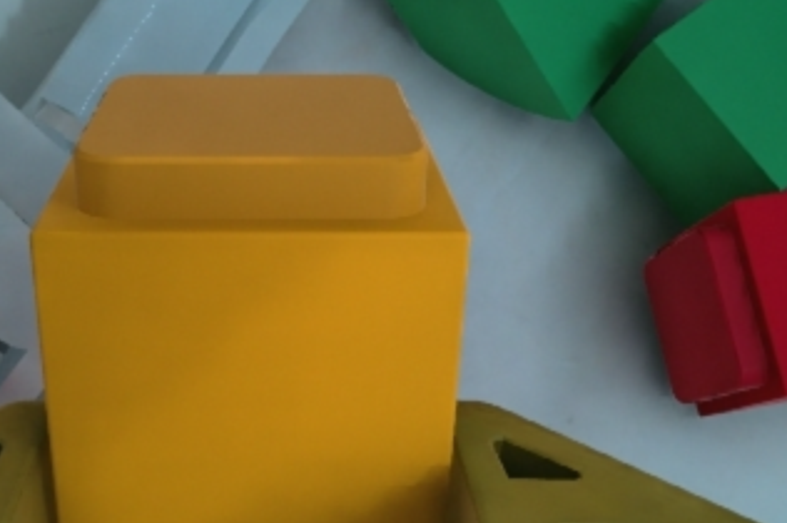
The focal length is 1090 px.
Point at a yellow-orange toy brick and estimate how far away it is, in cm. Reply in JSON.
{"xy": [272, 466], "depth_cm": 8.7}
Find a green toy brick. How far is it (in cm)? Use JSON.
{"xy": [748, 51], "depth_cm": 17.8}
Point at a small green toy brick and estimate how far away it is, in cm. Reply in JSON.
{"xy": [546, 38], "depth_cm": 18.7}
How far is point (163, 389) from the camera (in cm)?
8.4
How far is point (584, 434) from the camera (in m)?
0.197
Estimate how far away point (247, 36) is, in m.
0.173
